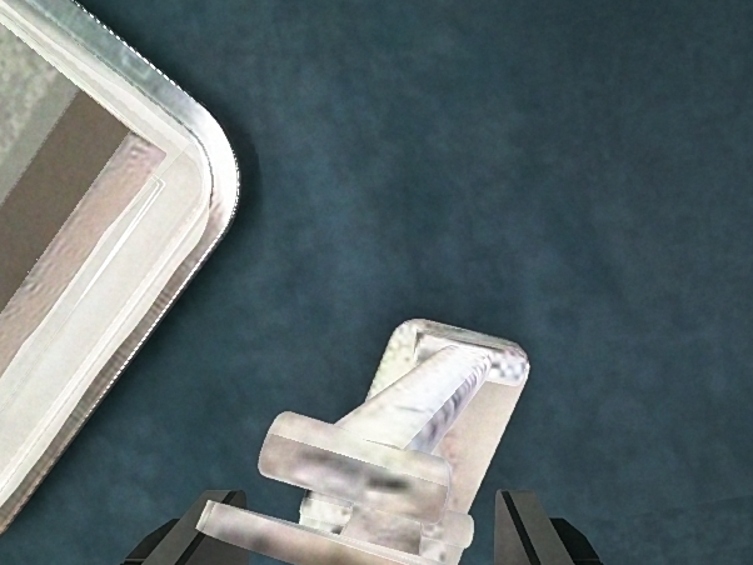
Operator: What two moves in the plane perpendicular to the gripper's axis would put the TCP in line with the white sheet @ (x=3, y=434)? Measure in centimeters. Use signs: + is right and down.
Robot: (-17.2, 2.2)
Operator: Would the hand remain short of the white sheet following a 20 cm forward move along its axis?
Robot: no
